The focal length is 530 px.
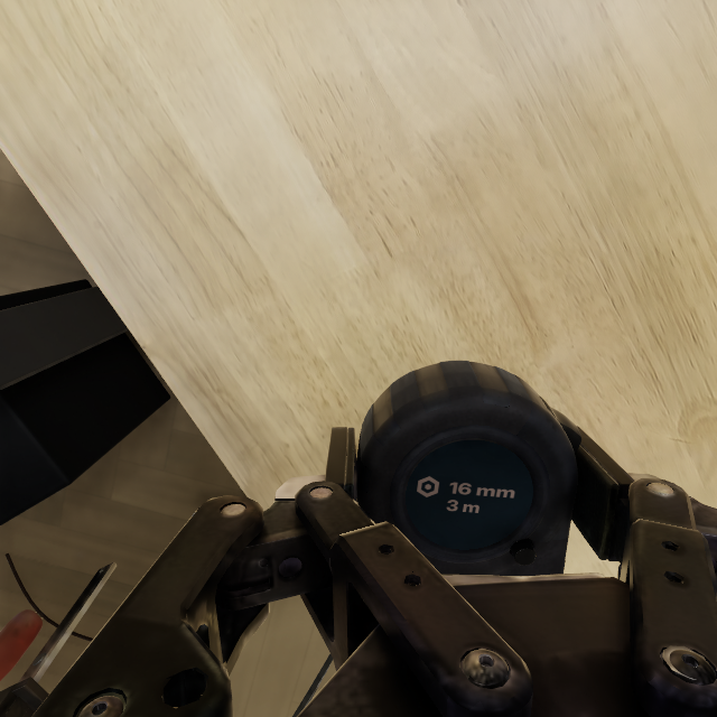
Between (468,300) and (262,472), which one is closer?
(468,300)

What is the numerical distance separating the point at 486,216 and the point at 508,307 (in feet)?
0.165

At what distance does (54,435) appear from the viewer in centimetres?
65.9

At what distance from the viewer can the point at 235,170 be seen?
281mm

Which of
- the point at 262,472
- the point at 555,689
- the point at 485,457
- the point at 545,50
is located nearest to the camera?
the point at 555,689

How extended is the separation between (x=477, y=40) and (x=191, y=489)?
100.4 cm

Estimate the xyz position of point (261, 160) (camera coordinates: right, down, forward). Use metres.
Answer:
(-0.051, -0.104, 0.280)

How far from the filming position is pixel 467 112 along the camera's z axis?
269mm

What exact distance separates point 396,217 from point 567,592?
22.5 centimetres

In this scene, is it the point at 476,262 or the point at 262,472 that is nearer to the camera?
the point at 476,262

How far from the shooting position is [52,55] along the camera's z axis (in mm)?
272

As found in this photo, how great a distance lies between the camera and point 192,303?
0.984 ft

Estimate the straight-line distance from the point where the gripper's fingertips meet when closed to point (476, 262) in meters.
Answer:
0.147

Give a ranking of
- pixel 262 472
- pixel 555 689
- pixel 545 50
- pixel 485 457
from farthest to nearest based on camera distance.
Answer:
pixel 262 472 → pixel 545 50 → pixel 485 457 → pixel 555 689

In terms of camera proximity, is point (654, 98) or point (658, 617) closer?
point (658, 617)

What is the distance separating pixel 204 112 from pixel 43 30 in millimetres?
89

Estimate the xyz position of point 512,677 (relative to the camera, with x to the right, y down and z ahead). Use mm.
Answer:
(19, 39, 66)

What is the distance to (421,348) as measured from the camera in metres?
0.300

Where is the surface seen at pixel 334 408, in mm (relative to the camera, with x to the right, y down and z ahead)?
(-14, 29, 311)

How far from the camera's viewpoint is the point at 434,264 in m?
0.288

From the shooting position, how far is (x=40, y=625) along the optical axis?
0.434m

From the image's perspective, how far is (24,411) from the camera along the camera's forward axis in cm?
63.5

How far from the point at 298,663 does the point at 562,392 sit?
1116 millimetres

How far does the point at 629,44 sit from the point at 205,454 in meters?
0.976

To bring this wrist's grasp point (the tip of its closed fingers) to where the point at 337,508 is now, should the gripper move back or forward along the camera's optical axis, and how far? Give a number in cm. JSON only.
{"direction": "back", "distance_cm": 5.7}

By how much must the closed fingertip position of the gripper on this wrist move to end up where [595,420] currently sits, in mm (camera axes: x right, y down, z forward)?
(106, 7, 136)

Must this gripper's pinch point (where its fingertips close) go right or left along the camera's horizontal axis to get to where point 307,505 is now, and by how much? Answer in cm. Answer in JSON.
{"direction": "left", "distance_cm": 4.0}
